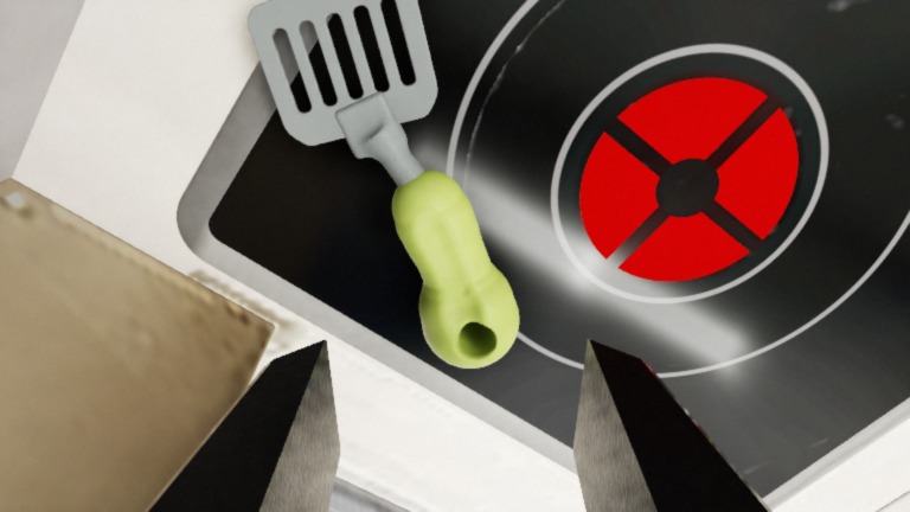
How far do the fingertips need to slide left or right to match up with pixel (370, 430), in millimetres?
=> left: 25 mm
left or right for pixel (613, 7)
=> right
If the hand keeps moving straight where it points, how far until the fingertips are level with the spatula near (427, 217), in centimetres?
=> 3.1 cm
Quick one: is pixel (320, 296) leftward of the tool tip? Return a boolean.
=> true
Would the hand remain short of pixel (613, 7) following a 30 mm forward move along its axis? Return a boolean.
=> true
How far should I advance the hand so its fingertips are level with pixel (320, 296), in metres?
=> 0.048 m
